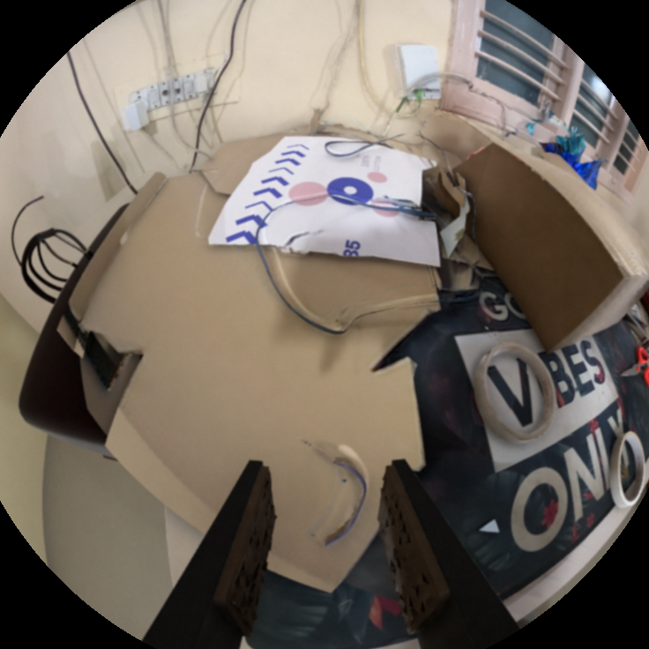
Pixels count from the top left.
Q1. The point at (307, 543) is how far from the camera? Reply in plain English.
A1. About 103 mm from the camera.

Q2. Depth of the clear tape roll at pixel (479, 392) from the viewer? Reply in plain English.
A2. About 157 mm from the camera.

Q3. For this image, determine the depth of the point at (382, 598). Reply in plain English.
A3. I'd say 85 mm.

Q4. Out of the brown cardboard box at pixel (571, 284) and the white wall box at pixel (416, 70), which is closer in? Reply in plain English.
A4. That would be the brown cardboard box.

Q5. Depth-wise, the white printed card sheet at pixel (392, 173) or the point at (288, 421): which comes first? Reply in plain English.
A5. That's the point at (288, 421).

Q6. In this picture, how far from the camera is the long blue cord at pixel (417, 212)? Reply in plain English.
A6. Roughly 253 mm.

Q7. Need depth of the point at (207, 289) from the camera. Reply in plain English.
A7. Close to 206 mm.

